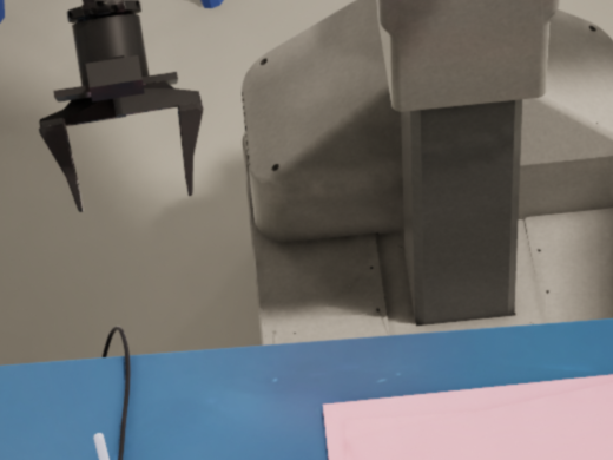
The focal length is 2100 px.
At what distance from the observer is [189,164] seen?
1.744 metres

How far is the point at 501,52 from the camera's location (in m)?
2.167

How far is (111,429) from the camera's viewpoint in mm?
1858

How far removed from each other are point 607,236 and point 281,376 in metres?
0.840

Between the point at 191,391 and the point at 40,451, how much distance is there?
0.144 m

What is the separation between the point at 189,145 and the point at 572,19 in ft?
3.417

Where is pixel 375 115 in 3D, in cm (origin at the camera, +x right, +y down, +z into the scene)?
(8.3, -13.8, 251.6)

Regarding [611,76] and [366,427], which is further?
[611,76]

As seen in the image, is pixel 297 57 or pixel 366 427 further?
pixel 297 57

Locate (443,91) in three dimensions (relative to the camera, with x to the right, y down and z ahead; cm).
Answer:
(14.5, -14.6, 220.4)

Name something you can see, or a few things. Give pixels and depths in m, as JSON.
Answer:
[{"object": "pink sheet", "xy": [446, 402], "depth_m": 1.852}]

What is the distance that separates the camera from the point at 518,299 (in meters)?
2.561

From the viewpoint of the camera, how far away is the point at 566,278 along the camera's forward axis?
8.441ft

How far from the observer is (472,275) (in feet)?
8.126

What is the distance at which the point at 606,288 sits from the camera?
2.560 m

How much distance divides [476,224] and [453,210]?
0.132ft

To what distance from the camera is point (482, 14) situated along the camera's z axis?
2.122 meters

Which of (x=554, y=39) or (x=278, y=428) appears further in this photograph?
(x=554, y=39)
